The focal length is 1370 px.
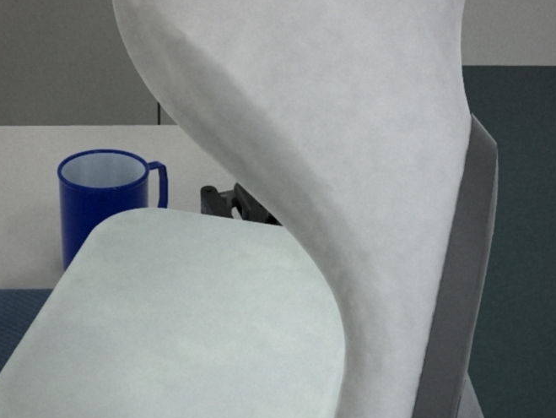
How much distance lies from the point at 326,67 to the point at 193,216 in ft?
1.677

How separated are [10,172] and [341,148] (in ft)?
3.056

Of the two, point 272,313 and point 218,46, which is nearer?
point 218,46

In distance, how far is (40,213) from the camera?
3.974ft

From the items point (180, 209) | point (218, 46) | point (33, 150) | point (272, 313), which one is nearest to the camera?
point (218, 46)

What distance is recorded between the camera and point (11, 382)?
0.740 meters

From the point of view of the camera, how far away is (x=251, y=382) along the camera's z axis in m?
0.748

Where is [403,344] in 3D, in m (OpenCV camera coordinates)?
(0.036, 0.039, 0.396)

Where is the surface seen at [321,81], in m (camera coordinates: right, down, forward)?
(0.012, -0.036, 0.385)

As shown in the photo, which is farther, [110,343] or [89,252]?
[89,252]

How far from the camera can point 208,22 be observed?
1.266 ft

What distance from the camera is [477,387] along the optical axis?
232.1 cm

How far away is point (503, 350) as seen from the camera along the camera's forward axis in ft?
7.950

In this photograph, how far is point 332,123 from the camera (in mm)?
387

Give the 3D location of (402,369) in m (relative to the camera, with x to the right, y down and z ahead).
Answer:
(0.036, 0.046, 0.396)

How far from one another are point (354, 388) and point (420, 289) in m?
0.036

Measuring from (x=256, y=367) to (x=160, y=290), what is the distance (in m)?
0.092

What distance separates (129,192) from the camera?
3.506 ft

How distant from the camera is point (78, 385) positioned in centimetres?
74.1

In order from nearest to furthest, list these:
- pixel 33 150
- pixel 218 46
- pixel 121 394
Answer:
pixel 218 46
pixel 121 394
pixel 33 150

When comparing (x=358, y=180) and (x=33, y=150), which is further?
(x=33, y=150)

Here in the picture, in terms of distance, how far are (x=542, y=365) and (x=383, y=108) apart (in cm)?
206.6

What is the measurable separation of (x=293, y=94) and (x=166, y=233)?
0.493 m
